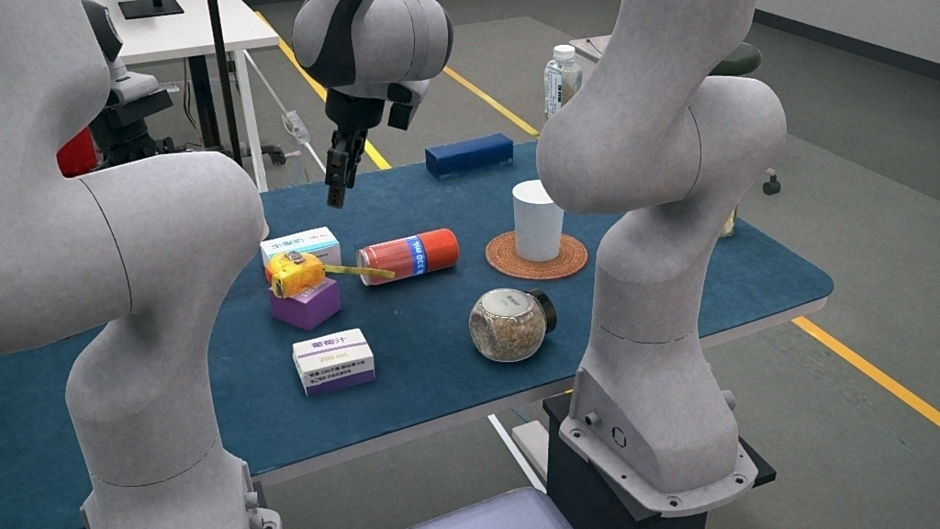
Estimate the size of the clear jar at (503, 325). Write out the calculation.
Actual size ≈ 9.9 cm
Edges: (469, 325), (546, 325)
Apparent size = 546 - 469 = 77 px
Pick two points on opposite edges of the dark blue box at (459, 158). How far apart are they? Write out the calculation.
Actual size ≈ 16.9 cm
Edges: (425, 166), (513, 148)
Apparent size = √((513 - 425)² + (166 - 148)²) = 90 px
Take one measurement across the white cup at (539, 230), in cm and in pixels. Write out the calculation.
Actual size ≈ 12.4 cm
Edges: (536, 180), (541, 261)
Apparent size = √((541 - 536)² + (261 - 180)²) = 81 px
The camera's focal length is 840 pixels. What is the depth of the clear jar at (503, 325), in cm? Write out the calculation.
Distance = focal length × actual size / apparent size = 840 × 9.9 / 77 = 108.0 cm
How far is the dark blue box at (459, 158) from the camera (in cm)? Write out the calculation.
Distance = focal length × actual size / apparent size = 840 × 16.9 / 90 = 157.7 cm
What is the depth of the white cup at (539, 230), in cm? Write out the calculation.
Distance = focal length × actual size / apparent size = 840 × 12.4 / 81 = 128.6 cm
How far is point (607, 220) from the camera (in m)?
1.40
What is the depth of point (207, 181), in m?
0.64
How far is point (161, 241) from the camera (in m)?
0.61
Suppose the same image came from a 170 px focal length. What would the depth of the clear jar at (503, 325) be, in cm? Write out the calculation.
Distance = focal length × actual size / apparent size = 170 × 9.9 / 77 = 21.9 cm
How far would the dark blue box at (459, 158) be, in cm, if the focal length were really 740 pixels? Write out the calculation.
Distance = focal length × actual size / apparent size = 740 × 16.9 / 90 = 139.0 cm
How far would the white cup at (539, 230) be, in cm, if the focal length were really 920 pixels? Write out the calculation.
Distance = focal length × actual size / apparent size = 920 × 12.4 / 81 = 140.8 cm
